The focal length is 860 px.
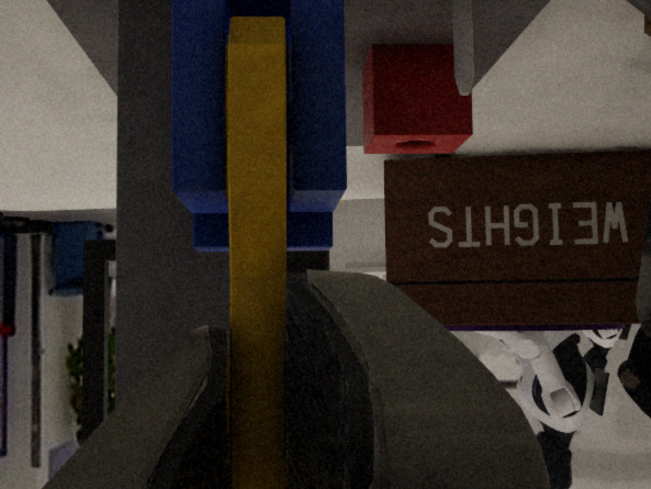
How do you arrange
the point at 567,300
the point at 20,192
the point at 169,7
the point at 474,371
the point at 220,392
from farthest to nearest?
the point at 20,192, the point at 567,300, the point at 169,7, the point at 220,392, the point at 474,371

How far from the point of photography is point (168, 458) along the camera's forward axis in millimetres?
99

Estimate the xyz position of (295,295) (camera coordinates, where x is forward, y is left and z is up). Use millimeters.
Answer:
(95, 3, -6)

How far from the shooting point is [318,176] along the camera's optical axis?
0.127 metres

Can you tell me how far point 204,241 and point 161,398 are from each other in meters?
0.056

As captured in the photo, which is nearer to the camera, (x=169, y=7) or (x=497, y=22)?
(x=169, y=7)

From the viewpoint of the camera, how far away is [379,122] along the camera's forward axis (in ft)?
0.900

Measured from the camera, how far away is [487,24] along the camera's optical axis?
0.853 ft

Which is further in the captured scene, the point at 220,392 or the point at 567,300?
the point at 567,300

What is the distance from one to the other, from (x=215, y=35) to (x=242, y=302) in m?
0.040

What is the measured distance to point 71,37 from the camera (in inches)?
11.69

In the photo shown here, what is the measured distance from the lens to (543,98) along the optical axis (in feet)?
1.297

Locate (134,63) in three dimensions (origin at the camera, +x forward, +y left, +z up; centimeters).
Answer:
(21.4, 4.8, 4.5)

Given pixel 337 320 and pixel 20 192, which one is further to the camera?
pixel 20 192

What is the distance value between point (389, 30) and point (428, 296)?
281 millimetres

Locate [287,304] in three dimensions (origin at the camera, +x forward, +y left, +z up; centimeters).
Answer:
(9.7, 0.4, -0.7)

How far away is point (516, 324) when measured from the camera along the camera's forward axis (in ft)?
1.694

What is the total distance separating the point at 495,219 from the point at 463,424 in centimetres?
44.9

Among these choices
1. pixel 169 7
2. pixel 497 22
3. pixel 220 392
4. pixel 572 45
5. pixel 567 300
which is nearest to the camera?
pixel 220 392

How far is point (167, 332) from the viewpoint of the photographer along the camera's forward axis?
8.23 inches

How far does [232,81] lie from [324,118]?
17mm

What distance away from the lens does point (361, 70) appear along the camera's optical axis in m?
0.307

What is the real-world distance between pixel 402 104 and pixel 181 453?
0.633ft
